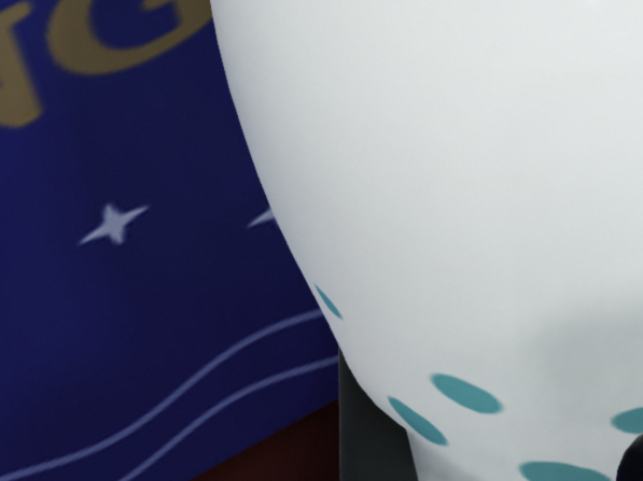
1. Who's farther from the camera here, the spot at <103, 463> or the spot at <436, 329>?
spot at <103, 463>
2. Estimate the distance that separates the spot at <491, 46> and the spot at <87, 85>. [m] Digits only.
0.101
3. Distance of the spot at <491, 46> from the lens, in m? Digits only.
0.187
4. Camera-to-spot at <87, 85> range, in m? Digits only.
0.281
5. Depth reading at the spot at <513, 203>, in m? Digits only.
0.196
